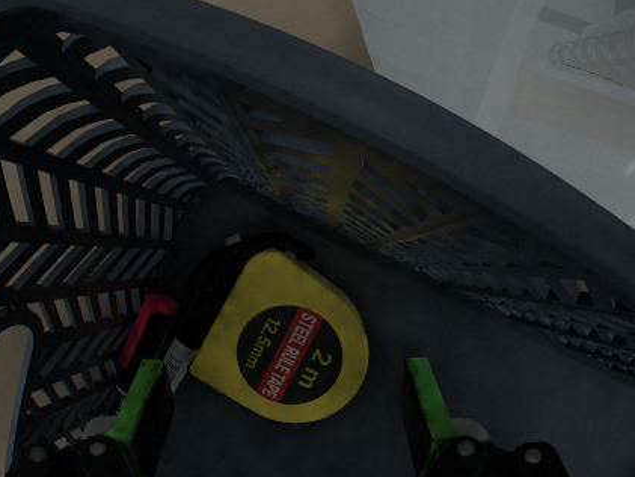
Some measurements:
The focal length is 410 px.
**Question:** If I'm looking through this camera, how far away is the spot at pixel [104, 55]? Reply in plain English.
**Answer:** It's roughly 0.164 m from the lens.

**Question:** Let me check the distance from the small yellow tape measure @ [279, 353] to the grey plastic basket @ [356, 156]. Reply in plain English.
**Answer:** My estimate is 0.108 m.

**Question:** Tell me the distance from the viewpoint to the small yellow tape measure @ [279, 353]. Reply in plain English.
**Answer:** It's 0.141 m away.

**Question:** Judge whether the grey plastic basket @ [356, 156] lies more than 0.02 m away from the camera.
**Answer:** Yes

**Question:** What's the depth to the spot at pixel [153, 443]? Reply in plain English.
**Answer:** Close to 0.110 m.

**Question:** distance from camera to the spot at pixel [151, 141]? Reply in plain English.
**Answer:** Roughly 0.099 m.

**Question:** Is the spot at pixel [539, 443] located more distant from the camera compared to the spot at pixel [507, 400]?
**Answer:** No

